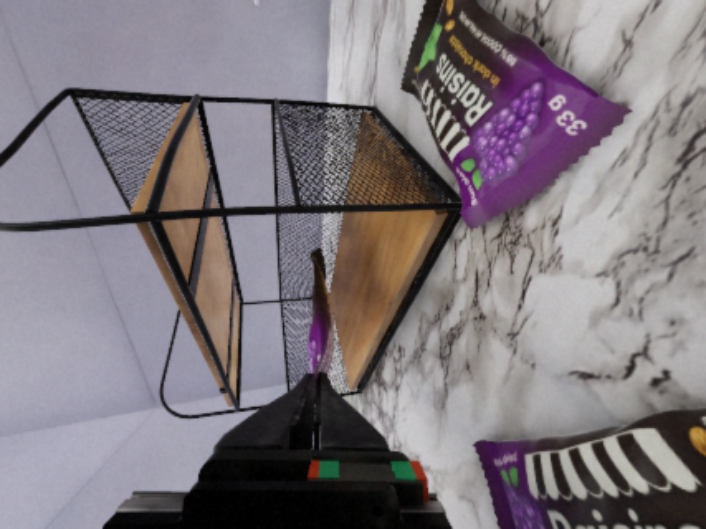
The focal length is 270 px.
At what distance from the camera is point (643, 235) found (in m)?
0.090

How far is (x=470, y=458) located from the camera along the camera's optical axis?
0.170 m

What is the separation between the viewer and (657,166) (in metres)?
0.086

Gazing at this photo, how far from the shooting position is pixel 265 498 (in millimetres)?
60

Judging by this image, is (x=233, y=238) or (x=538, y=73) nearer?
(x=538, y=73)

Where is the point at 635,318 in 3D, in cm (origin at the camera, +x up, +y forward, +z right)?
(-1.7, 9.3, 8.8)

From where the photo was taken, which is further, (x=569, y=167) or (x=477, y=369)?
(x=477, y=369)

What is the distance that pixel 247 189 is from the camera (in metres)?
0.470

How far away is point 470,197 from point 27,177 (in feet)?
1.973

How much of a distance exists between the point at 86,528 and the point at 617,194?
0.817 meters

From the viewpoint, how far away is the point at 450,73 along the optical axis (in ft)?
0.454

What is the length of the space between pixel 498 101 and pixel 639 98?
0.045 m

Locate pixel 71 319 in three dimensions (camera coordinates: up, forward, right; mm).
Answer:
(-107, 470, -550)

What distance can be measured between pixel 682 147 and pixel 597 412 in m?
0.088

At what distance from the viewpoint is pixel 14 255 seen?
0.395 meters

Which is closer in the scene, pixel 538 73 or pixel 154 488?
pixel 538 73

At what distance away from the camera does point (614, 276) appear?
0.319 feet

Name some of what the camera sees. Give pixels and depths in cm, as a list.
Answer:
- purple snack packet [323, 334]: 15.5 cm
- shelf [366, 280]: 27.0 cm
